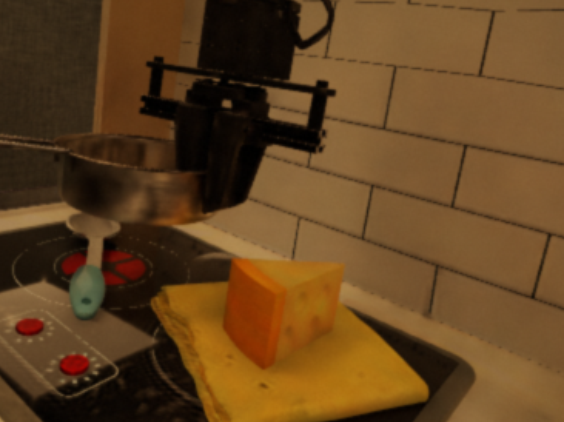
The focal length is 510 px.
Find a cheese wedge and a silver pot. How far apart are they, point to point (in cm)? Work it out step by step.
Cheese wedge: pixel (268, 319), depth ≈ 20.9 cm
Silver pot: pixel (144, 173), depth ≈ 22.8 cm
Difference in the image plane ≈ 8.1 cm
Depth difference = 22.8 − 20.9 = 1.9 cm
Straight-line distance = √(difference in the image plane² + depth difference²) = √(8.1² + 1.9²) = 8.3 cm
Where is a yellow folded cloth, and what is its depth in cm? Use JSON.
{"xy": [193, 321], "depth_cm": 24.2}
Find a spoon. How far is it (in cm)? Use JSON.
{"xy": [87, 298], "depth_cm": 26.0}
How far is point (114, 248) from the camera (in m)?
0.343
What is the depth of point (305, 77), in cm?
35.7
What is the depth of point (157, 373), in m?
0.217
